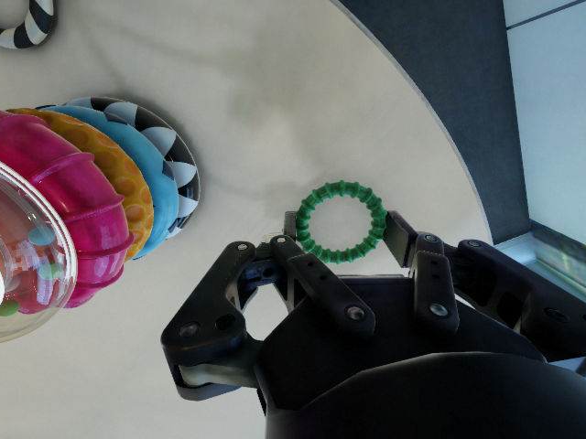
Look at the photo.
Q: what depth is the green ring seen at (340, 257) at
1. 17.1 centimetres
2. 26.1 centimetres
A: 1
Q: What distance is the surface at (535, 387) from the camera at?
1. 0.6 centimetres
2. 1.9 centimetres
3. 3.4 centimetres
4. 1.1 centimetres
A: 3
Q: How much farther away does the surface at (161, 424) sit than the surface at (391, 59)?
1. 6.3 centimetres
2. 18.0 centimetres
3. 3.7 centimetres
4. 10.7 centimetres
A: 2
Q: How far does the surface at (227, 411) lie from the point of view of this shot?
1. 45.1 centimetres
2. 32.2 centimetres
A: 2
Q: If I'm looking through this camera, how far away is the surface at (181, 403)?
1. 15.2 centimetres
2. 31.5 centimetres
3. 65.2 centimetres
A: 2
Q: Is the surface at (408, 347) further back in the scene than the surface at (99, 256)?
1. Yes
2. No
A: 2
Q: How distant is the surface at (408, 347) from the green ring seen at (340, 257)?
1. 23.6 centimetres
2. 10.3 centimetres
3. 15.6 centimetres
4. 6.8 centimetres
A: 2
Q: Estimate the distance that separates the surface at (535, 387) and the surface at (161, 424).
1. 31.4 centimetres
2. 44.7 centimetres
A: 2
